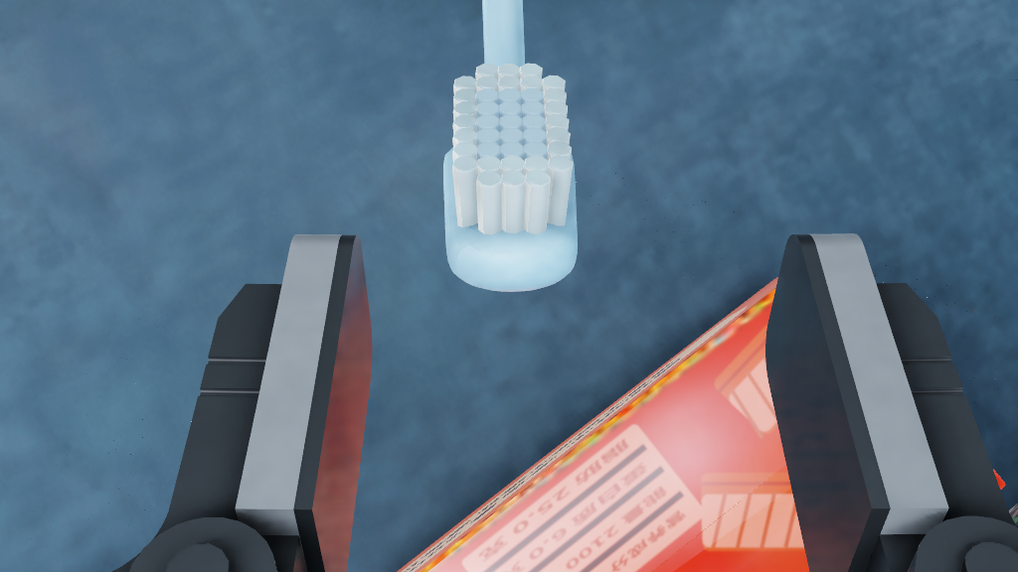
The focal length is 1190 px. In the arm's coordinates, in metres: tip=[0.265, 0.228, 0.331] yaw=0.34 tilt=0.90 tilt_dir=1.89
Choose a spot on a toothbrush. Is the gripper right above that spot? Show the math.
Toothbrush: pixel (487, 235)
Spot straight below the gripper: (516, 378)
Gap right in the image ~ -0.009 m
Gap up in the image ~ 0.010 m
Image right, in the arm's axes = (cos(yaw), sin(yaw)) = (cos(0.34), sin(0.34)) = (0.943, 0.333)
Image up, in the arm's axes = (-sin(yaw), cos(yaw)) = (-0.333, 0.943)
Move = gap right * image right + gap up * image up = -0.009 * (0.943, 0.333) + 0.010 * (-0.333, 0.943) = (-0.012, 0.006) m
Target = tip + move = (0.265, 0.228) + (-0.012, 0.006) = (0.253, 0.234) m
Distance to move = sqrt((-0.012)**2 + 0.006**2) = 0.013 m
Lined up (within 0.02 m)? 0.013 < 0.02, so yes
